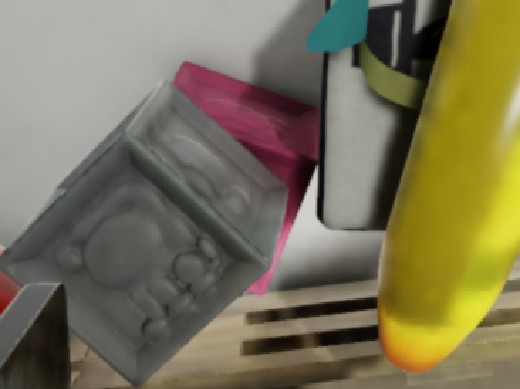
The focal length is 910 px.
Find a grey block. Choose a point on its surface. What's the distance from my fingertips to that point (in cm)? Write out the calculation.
Where the fingertips would meet: at (310, 303), depth ≈ 17.6 cm
Grey block: at (169, 269), depth ≈ 24.7 cm
Ahead = object depth - fingertip depth = 24.7 - 17.6 = 7.1 cm
Right of the fingertips ≈ -3.9 cm
Down from the fingertips ≈ 0.5 cm
Distance = sqrt(ahead^2 + right^2 + down^2) = sqrt(7.1^2 + (-3.9)^2 + 0.5^2) = 8.1 cm
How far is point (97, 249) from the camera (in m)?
0.245
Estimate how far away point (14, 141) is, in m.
0.348
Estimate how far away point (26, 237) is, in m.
0.242
